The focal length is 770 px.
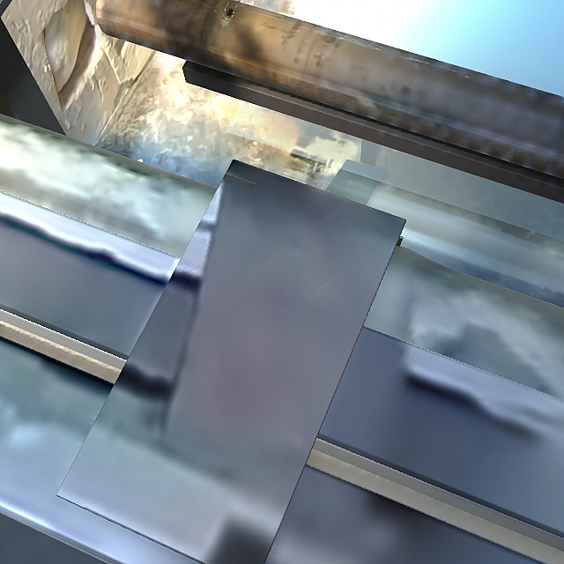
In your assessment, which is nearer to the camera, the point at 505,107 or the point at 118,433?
the point at 118,433

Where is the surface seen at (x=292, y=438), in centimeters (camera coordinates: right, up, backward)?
(0.5, -7.4, -36.3)

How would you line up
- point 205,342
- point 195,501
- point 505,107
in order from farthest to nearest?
1. point 505,107
2. point 205,342
3. point 195,501

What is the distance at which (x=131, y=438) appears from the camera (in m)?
0.367

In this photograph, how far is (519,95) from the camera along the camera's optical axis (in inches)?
29.84

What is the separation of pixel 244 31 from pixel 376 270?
50.2cm

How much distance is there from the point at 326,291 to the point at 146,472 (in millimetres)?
124

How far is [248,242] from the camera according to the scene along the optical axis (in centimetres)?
40.4

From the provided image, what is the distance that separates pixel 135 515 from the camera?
0.353 metres

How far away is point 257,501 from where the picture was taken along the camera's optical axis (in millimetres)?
352

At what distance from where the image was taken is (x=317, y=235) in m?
0.403

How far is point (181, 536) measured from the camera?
34.8cm

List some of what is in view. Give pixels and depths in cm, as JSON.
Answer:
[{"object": "flat grey strip", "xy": [195, 411], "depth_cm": 37.0}, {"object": "brown pipe", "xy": [423, 100], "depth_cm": 77.5}]

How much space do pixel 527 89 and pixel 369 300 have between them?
1.549 ft

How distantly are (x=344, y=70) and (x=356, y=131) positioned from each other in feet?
0.289

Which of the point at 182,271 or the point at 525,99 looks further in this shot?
the point at 525,99

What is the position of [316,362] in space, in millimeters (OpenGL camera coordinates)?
(17, -39, -377)

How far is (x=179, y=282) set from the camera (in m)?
0.397
